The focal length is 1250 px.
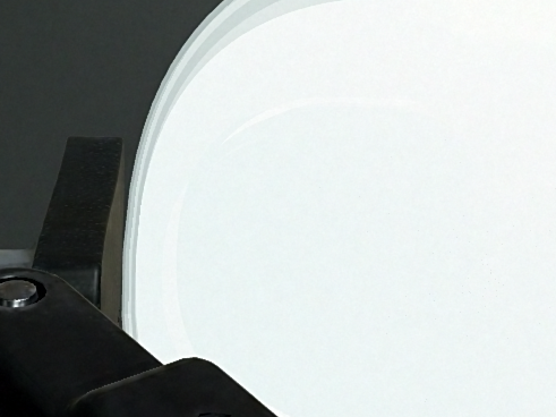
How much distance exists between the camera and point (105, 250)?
0.428 ft

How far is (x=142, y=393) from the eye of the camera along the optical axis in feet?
0.308

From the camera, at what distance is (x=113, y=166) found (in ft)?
0.475

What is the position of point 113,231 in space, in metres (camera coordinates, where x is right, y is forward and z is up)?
(-0.019, 0.141, -0.003)

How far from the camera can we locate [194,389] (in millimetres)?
95

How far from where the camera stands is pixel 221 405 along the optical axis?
0.306 ft

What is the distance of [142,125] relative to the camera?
1.221 feet

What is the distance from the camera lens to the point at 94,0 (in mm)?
373

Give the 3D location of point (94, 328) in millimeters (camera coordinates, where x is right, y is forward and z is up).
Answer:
(-16, 109, -10)

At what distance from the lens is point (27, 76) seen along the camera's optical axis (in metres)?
0.370

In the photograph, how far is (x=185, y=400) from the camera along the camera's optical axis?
0.093m

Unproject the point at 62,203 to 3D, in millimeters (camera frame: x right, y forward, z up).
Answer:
(-24, 136, 1)
